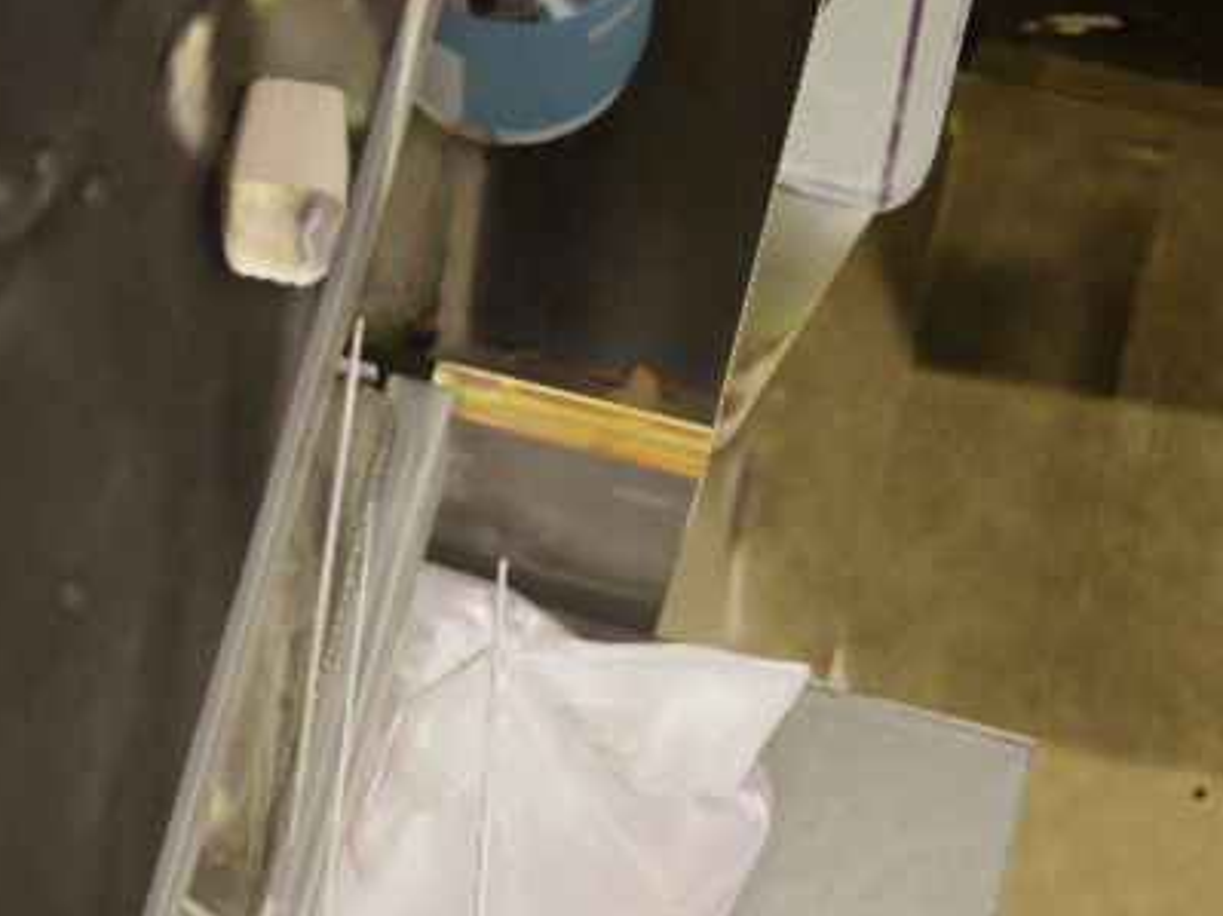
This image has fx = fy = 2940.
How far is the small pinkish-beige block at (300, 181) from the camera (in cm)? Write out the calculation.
Physical size ≈ 2.3 cm
Opposite edges: (227, 170), (346, 189)
Size in the image = sqrt((346 - 227)^2 + (189 - 170)^2) = 121 px
Depth = focal length * physical size / size in the image = 2940 * 2.3 / 121 = 55.9 cm
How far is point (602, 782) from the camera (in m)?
1.003
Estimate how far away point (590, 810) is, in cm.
99.8
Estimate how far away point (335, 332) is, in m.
0.582
